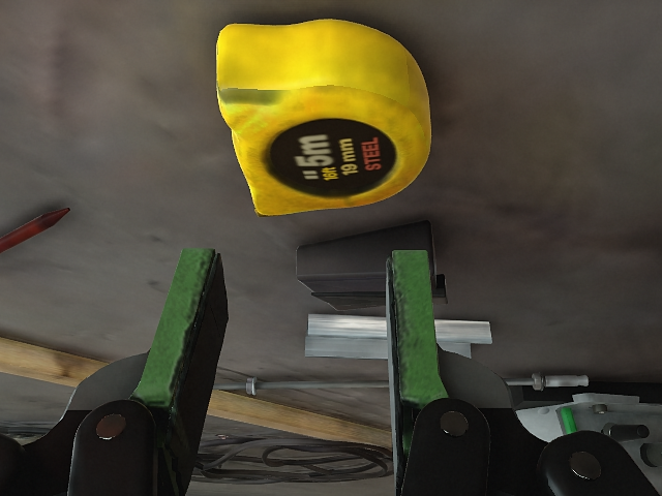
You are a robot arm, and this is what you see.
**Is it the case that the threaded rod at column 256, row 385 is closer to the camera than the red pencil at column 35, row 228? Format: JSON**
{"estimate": false}

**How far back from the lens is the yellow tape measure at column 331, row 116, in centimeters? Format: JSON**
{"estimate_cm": 16.8}

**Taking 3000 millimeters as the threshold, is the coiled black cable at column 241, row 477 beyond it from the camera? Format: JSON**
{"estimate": false}

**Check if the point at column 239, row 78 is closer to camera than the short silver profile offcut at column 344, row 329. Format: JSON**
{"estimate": true}

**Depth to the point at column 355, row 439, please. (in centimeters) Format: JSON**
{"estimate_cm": 69.4}

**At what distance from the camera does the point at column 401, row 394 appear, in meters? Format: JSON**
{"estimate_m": 0.096}

